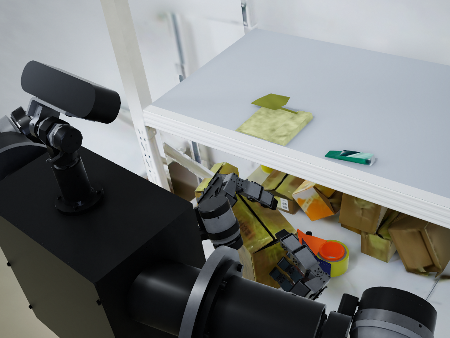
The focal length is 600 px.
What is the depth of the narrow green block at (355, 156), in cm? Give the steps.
Physical size ≈ 9.7 cm
Endpoints: (328, 151), (375, 160)
Apparent size = sqrt((375 - 328)^2 + (160 - 151)^2) = 48 px
Depth = focal length * physical size / apparent size = 600 * 9.7 / 48 = 121.2 cm
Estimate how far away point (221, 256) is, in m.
0.734
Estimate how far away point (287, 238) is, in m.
1.316
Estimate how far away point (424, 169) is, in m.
1.169
